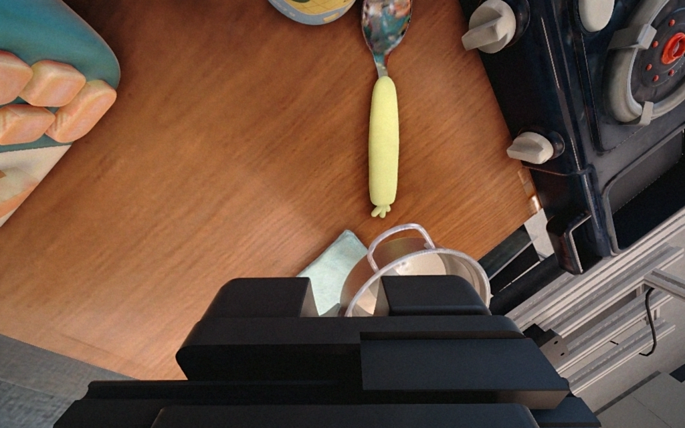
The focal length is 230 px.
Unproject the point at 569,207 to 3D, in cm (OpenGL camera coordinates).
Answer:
(19.9, 0.6, -20.1)

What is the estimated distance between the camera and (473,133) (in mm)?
185

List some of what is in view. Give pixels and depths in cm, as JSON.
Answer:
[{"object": "spoon", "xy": [390, 21], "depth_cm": 13.9}]

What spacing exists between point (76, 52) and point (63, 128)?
0.039 metres

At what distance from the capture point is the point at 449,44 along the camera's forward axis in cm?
15.5

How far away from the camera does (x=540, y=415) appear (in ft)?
0.111

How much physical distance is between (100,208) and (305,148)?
137 millimetres

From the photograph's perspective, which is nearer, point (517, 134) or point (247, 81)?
point (247, 81)

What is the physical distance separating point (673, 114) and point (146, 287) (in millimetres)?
411

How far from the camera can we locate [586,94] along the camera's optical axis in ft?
0.465

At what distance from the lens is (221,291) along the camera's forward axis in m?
0.049

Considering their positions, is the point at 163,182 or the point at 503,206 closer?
the point at 163,182

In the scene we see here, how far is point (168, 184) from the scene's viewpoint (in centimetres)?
15.1

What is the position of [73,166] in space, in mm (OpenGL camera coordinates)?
(-160, 28, -136)

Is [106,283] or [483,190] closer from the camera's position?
[106,283]

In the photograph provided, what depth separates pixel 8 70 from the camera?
2.67 inches

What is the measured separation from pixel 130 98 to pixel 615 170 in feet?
1.096

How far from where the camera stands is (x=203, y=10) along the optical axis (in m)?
0.122
